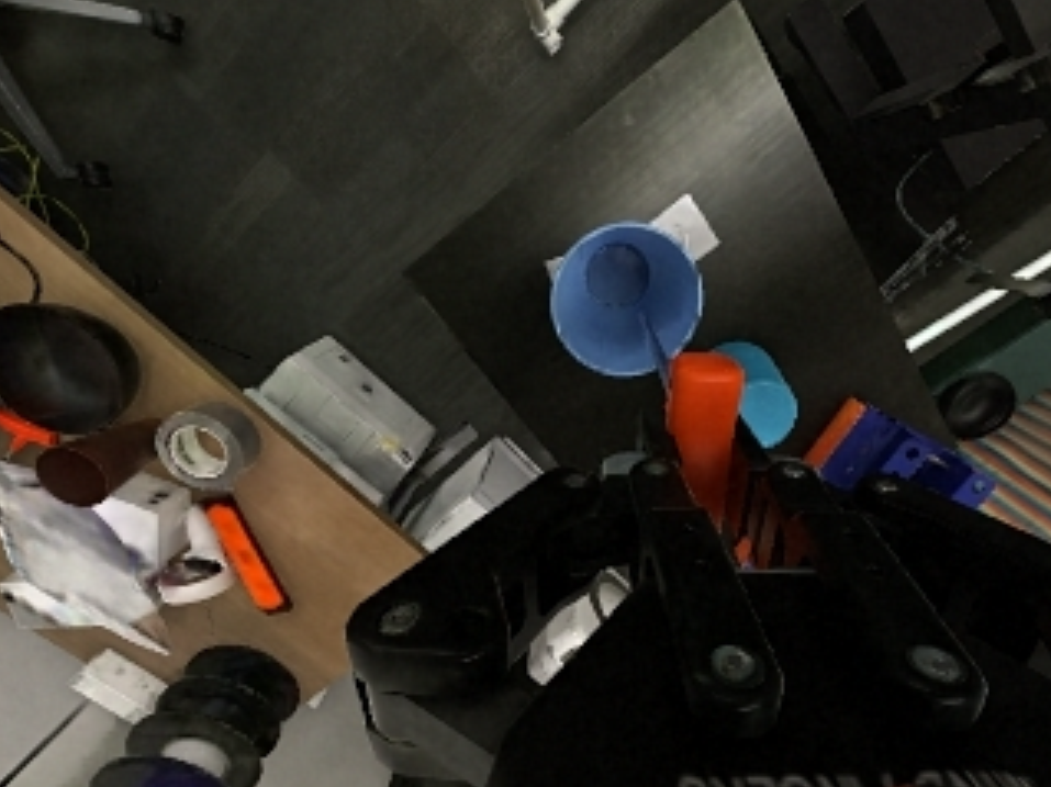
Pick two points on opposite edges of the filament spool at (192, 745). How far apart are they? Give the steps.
True span ≈ 19.6 cm
Endpoints: (135, 725), (263, 771)
Apparent span = √((263 − 135)² + (771 − 725)²) = 136 px
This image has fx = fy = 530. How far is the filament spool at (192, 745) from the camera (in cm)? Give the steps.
Distance from the camera = focal length × true span / apparent span = 530 × 19.6 / 136 = 76.4 cm
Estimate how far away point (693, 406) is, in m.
0.135
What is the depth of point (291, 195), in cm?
130.6
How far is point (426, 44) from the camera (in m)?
1.188
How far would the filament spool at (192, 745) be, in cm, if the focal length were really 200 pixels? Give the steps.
Distance from the camera = focal length × true span / apparent span = 200 × 19.6 / 136 = 28.8 cm
